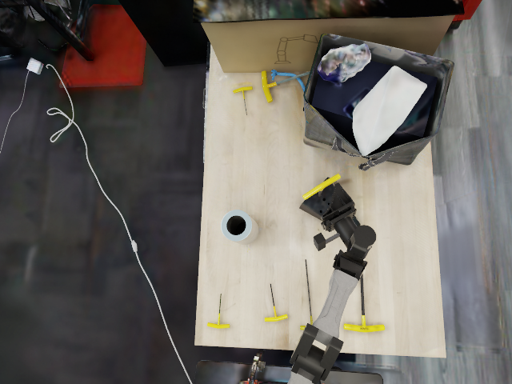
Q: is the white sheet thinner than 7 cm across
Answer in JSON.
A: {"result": false}
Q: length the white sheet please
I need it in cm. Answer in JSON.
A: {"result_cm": 23.4}
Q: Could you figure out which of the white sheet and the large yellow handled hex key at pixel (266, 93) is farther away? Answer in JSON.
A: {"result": "large yellow handled hex key"}
